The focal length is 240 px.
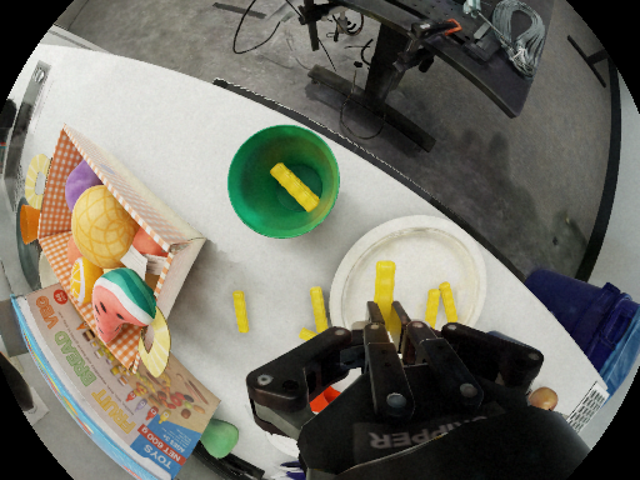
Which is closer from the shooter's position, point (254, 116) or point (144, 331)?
point (144, 331)

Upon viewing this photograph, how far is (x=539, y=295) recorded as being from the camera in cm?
89.6

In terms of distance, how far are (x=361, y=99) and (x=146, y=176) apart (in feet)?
2.92

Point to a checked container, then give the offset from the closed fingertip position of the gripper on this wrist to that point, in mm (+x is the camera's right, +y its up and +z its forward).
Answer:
(131, 338), offset (-270, -66, 45)

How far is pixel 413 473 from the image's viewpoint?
23 millimetres

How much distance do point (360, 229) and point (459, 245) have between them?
0.347 feet

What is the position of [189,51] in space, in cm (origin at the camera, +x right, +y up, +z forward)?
(-83.2, 119.9, 100.6)

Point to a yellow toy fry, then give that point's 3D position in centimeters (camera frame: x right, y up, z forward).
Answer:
[384, 296], at (4.3, -3.8, 15.0)

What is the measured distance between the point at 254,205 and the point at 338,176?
7.5cm

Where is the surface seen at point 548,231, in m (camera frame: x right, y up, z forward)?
(1.456, 0.052, 1.011)

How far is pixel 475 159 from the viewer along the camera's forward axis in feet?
3.29

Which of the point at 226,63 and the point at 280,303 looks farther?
the point at 226,63

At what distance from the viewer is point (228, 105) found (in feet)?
0.74

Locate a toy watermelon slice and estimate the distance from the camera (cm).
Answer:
[126, 286], 13.8 cm

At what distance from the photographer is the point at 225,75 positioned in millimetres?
1025

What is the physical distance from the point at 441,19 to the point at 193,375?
0.69 metres

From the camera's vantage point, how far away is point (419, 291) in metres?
0.24

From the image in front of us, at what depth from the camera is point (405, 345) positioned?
0.11 metres

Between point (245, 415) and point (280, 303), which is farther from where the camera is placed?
point (245, 415)

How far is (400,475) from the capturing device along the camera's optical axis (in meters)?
0.02
